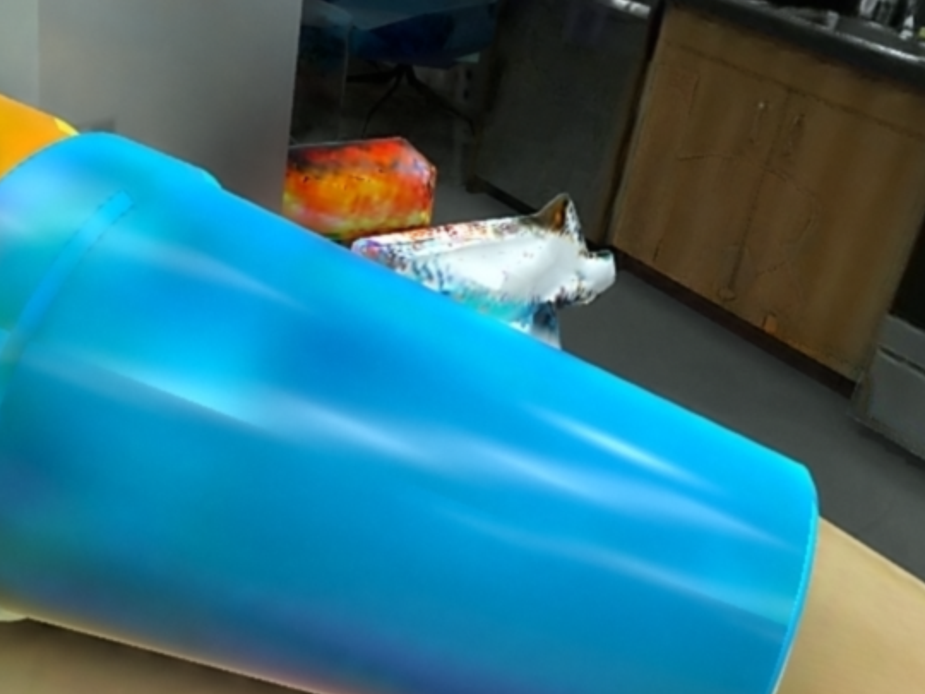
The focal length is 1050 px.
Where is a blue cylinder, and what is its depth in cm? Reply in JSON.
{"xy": [278, 420], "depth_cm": 16.1}
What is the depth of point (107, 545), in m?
0.161
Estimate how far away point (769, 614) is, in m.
0.167
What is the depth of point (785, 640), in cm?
16.7
